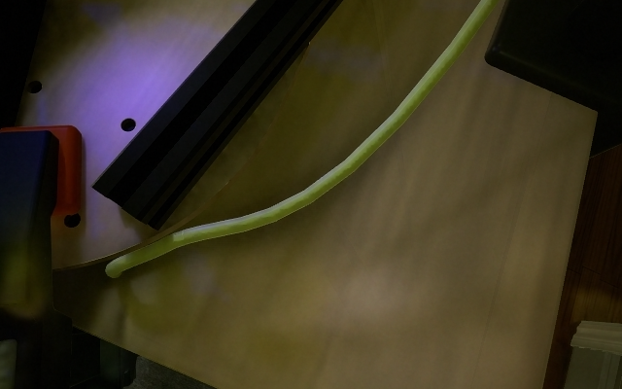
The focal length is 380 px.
Operator: So which is further, the surface at <228, 60> or the surface at <579, 46>?
Robot: the surface at <579, 46>
Operator: What depth does the camera see the surface at <32, 124> at? (Unit: centimetres)
Robot: ~14.3 centimetres
Operator: Looking at this photo, what's the depth of the surface at <393, 110>? (Unit: centimetres)
Robot: ~16.2 centimetres
Operator: depth from camera for the surface at <104, 115>
(Unit: centimetres)
Robot: ~14.6 centimetres
